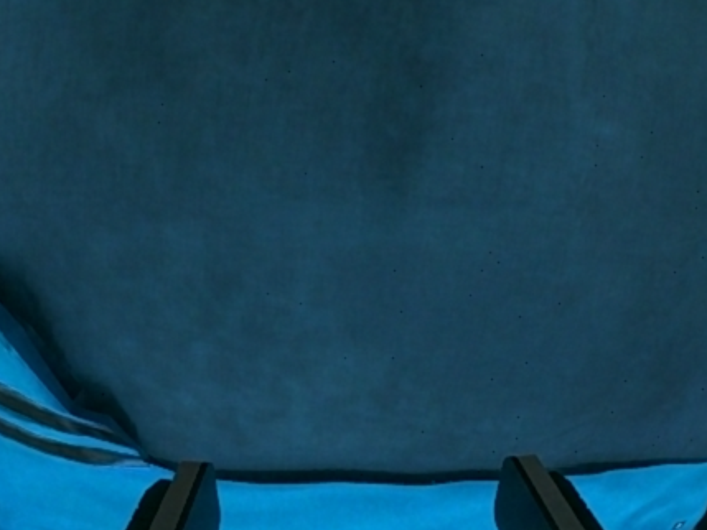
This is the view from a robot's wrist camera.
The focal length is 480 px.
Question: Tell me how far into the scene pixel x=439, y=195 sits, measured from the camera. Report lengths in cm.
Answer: About 18.6 centimetres from the camera.

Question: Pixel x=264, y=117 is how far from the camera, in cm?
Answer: The depth is 17.3 centimetres.

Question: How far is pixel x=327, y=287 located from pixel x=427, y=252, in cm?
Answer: Just about 4.3 centimetres.

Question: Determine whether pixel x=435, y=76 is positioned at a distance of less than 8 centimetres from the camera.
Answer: no

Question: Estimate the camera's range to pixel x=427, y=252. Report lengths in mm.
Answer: I'd say 194 millimetres.

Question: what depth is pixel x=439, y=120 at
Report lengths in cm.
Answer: 17.7 centimetres.

